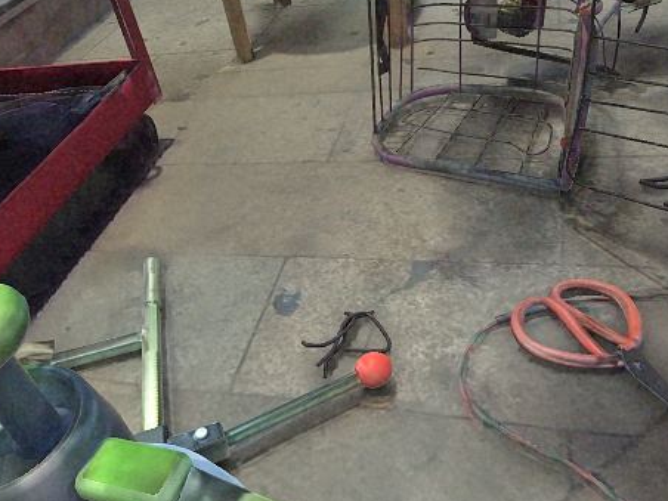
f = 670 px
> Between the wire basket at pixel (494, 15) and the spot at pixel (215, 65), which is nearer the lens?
the wire basket at pixel (494, 15)
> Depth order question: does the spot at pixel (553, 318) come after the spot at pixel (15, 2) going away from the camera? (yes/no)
no
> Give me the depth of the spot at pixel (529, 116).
approx. 927 millimeters
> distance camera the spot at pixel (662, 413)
approx. 546 millimeters
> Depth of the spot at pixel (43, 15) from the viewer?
approx. 1399 millimeters
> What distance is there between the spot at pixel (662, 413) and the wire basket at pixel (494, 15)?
approx. 574 millimeters
